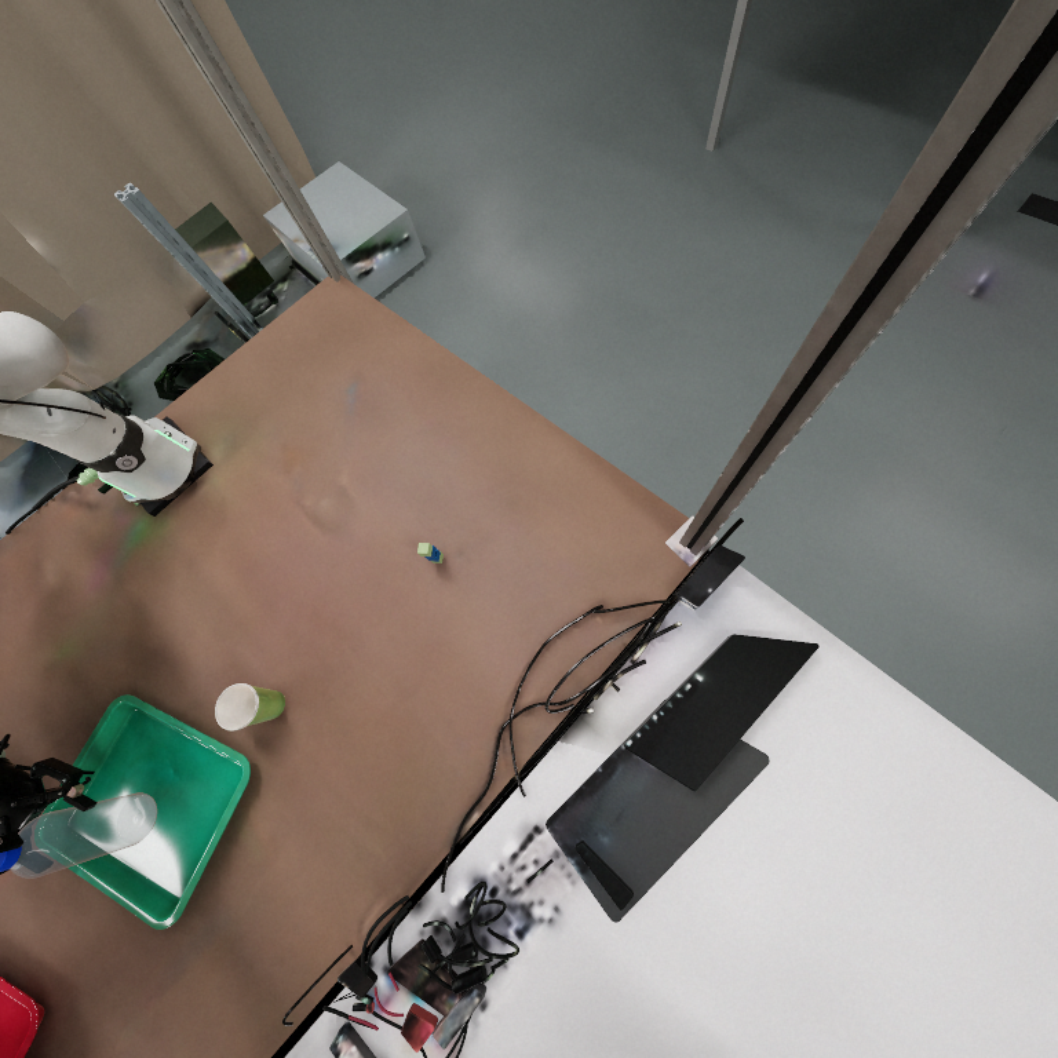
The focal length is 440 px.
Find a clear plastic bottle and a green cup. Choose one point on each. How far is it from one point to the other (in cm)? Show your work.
Clear plastic bottle: pixel (61, 846), depth: about 63.1 cm
Green cup: pixel (237, 697), depth: about 77.3 cm
Gap in the image plane: about 22.3 cm
Depth gap = 77.3 - 63.1 = 14.2 cm
Straight-line distance = sqrt(gap in the image plane^2 + depth gap^2) = sqrt(22.3^2 + 14.2^2) = 26.4 cm
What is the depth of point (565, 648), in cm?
78.8
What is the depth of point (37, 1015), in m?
0.671
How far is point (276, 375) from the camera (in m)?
1.092
